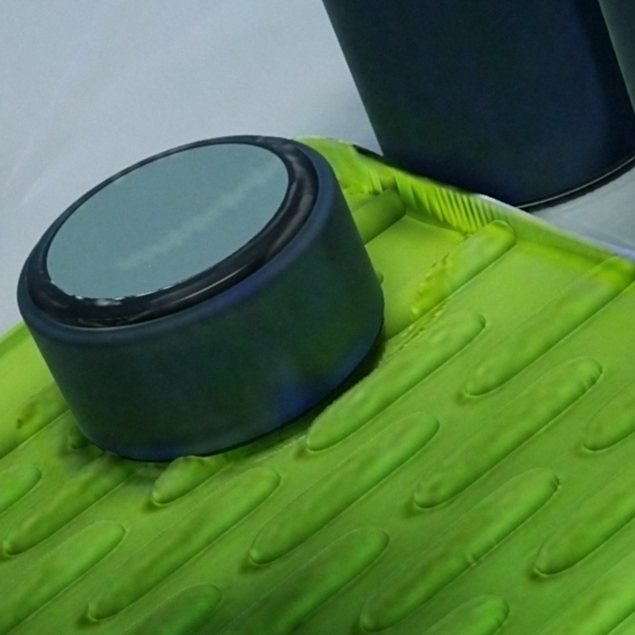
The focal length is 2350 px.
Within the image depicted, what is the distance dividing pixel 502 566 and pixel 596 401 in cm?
4.1

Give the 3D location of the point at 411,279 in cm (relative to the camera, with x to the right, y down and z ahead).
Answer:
(1.8, -0.7, 45.4)

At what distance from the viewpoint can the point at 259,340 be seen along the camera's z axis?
0.413 m

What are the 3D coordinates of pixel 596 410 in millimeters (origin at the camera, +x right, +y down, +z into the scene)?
(47, 16, 400)

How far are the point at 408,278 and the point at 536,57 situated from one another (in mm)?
49

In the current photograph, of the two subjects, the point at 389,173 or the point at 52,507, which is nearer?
the point at 52,507

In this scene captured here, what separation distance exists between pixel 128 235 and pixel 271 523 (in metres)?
0.066

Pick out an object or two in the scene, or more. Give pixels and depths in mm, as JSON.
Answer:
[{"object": "lid", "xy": [257, 333], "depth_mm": 412}]

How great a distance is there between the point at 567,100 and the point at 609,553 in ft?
0.373

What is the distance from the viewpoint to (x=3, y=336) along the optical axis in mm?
486

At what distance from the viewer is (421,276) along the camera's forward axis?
0.445m

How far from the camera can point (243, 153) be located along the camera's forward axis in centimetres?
44.2

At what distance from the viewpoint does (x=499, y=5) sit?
0.439 meters

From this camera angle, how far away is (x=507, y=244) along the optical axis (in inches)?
17.72

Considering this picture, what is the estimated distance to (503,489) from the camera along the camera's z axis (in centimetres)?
38.5

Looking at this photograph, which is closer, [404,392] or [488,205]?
[404,392]

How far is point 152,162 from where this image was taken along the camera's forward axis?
0.452 m
